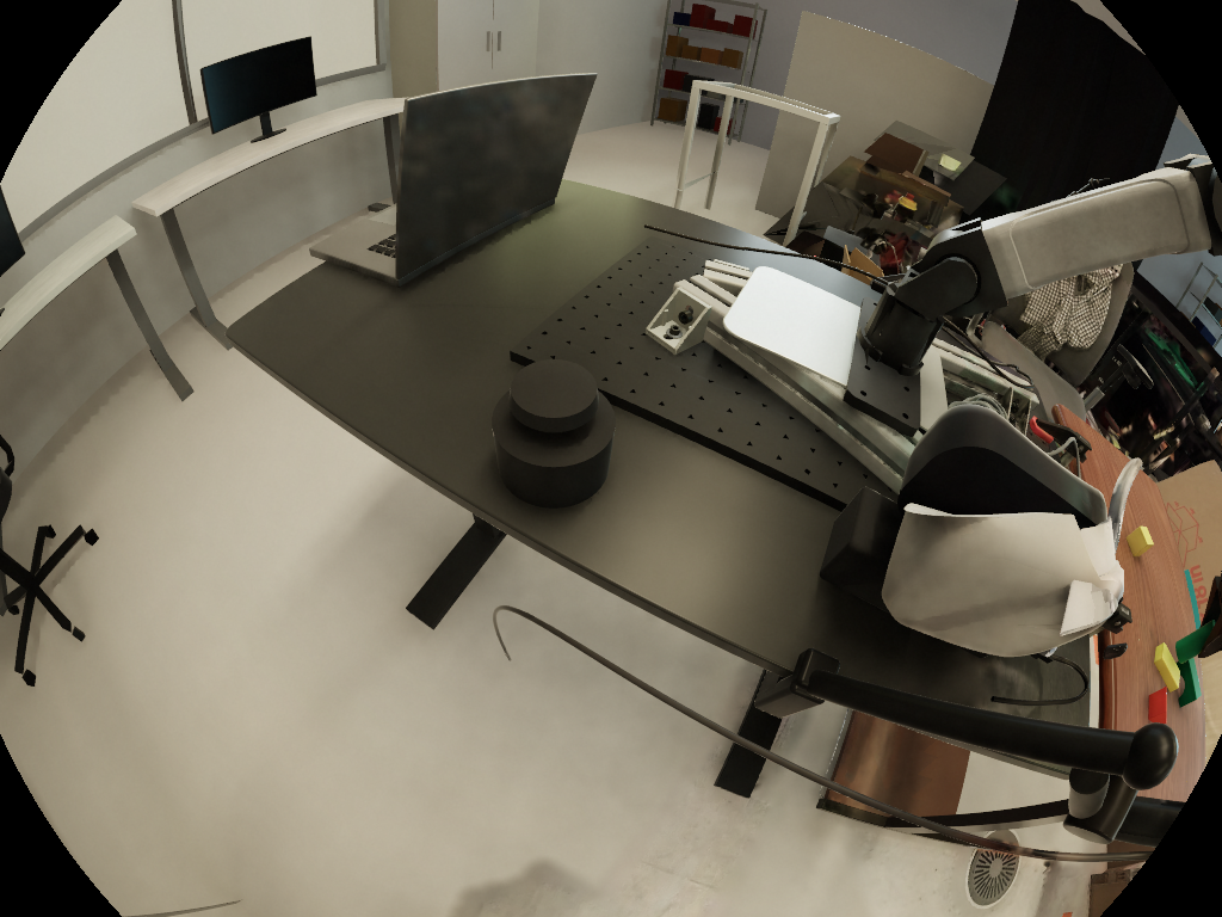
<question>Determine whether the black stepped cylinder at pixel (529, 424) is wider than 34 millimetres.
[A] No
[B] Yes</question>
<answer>[B] Yes</answer>
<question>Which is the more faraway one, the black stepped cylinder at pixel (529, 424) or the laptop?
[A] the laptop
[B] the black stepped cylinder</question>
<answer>[A] the laptop</answer>
